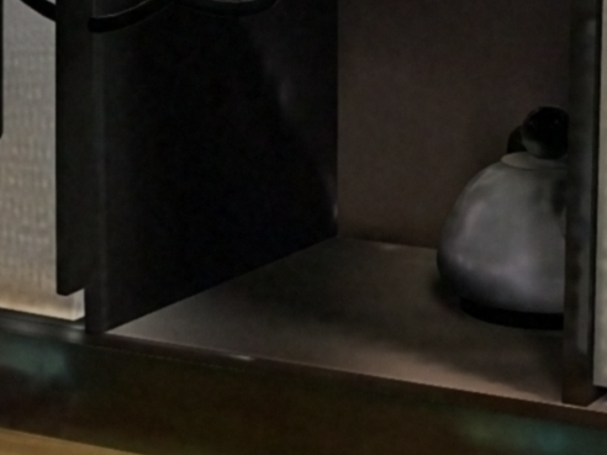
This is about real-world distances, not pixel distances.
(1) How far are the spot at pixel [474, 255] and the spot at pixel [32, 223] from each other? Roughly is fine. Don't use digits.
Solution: twenty-five centimetres
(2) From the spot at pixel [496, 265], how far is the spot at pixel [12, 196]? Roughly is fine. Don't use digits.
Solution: twenty-eight centimetres
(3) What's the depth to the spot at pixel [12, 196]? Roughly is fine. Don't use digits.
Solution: one hundred thirty-nine centimetres
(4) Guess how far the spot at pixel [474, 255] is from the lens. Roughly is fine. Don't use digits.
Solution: one hundred thirty-nine centimetres
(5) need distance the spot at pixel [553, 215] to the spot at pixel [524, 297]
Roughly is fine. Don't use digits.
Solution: five centimetres
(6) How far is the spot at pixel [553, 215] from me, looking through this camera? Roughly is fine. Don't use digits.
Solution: one hundred thirty-eight centimetres
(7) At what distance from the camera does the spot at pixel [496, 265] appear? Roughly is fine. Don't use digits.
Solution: one hundred thirty-eight centimetres
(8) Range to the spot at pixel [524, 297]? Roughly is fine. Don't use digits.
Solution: one hundred thirty-eight centimetres
